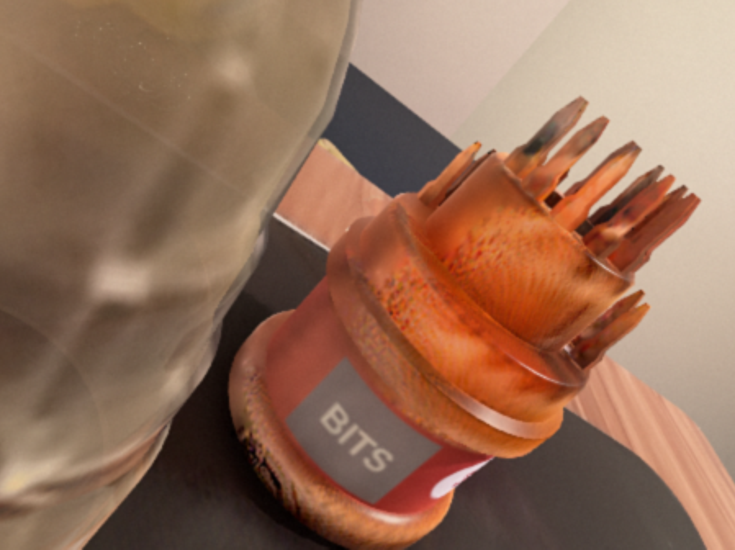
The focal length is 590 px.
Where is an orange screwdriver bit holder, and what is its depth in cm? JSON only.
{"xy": [478, 287], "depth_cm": 9.1}
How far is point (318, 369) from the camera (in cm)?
9.9
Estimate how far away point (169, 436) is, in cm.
9.8
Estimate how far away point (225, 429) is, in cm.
10.6
